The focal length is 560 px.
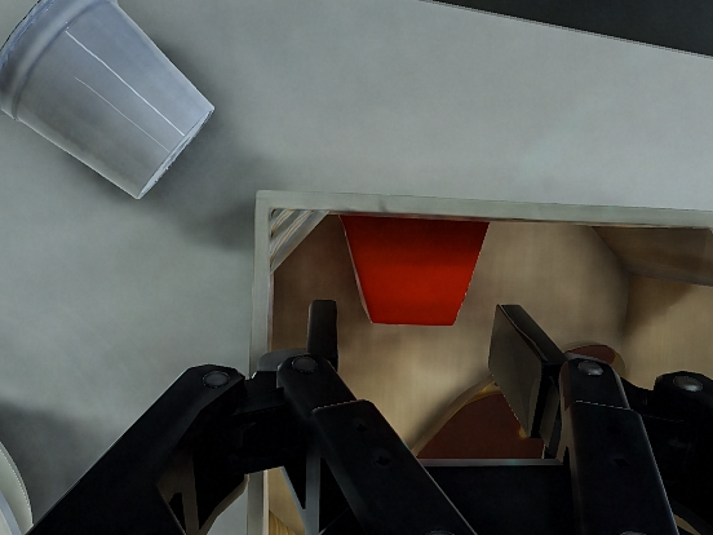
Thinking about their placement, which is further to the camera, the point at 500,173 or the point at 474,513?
the point at 500,173

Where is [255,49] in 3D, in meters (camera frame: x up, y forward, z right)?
(0.072, 0.191, -0.034)

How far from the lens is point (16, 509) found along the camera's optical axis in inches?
6.50

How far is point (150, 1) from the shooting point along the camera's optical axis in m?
0.19

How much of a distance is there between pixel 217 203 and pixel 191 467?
0.376ft

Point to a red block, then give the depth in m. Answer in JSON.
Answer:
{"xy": [397, 282], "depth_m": 0.160}

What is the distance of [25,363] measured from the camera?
19.4cm

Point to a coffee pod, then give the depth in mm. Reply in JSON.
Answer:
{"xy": [123, 76], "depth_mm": 151}

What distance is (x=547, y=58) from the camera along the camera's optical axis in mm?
199

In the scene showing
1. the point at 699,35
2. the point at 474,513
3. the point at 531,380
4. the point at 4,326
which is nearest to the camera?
the point at 474,513

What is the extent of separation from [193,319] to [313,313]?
2.56 inches

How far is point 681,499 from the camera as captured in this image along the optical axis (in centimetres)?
11.9

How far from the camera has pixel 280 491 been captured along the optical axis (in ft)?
0.66

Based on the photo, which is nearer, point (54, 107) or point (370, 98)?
point (54, 107)

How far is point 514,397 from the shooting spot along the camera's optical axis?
14.9 centimetres

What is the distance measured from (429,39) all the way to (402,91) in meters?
0.02

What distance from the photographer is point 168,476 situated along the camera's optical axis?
8.8 centimetres

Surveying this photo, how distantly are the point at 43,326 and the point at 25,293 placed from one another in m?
0.01

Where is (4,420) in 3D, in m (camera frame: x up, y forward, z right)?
(-0.055, 0.195, -0.127)
